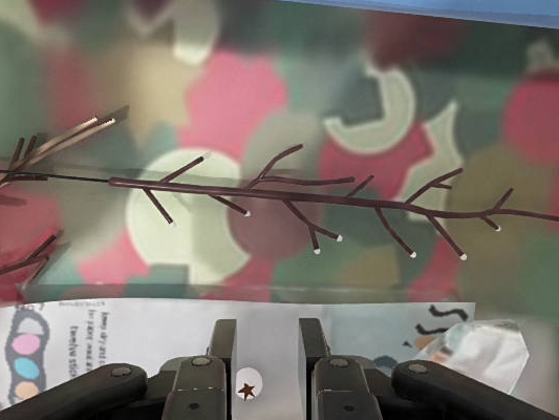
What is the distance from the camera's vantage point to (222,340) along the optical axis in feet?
0.475

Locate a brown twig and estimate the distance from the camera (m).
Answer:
(113, 182), 0.199 m

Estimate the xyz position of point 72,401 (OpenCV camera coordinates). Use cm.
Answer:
(-4.2, 3.9, 10.2)

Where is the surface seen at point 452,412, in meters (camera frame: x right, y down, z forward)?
(0.036, 0.042, 0.107)

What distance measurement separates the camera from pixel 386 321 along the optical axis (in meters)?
0.216

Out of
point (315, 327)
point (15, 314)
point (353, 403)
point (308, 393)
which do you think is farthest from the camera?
point (15, 314)

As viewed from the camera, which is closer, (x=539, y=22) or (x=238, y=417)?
(x=539, y=22)

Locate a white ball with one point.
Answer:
[246, 378]

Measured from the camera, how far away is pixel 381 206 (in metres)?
0.208

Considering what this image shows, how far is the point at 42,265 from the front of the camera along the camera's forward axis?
0.201m

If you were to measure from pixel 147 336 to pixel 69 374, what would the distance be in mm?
36

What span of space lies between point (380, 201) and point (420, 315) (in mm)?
52

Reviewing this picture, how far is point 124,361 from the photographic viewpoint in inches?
8.30

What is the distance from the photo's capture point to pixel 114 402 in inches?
4.27

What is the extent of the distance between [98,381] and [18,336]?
11.3cm

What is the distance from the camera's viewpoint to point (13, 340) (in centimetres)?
20.3

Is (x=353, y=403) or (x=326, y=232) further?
(x=326, y=232)

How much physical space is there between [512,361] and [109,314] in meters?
0.170

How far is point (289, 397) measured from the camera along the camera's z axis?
0.715 ft
